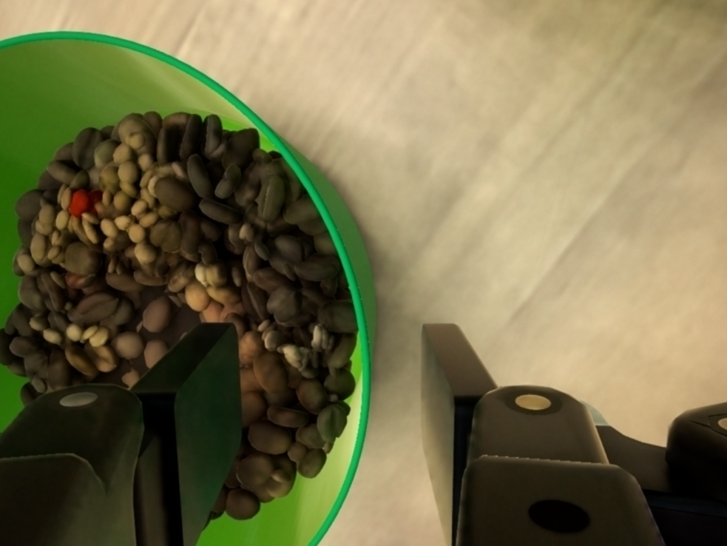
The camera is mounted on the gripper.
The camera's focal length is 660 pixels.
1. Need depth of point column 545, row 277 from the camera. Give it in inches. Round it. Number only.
6
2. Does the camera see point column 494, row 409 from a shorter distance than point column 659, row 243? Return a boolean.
true
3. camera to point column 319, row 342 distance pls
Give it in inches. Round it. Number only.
6
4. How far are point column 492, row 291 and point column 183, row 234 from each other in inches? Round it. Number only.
3
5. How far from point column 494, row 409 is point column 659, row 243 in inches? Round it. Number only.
4
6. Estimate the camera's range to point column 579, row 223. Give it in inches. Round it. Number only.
6
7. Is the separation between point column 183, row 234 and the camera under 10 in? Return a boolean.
true
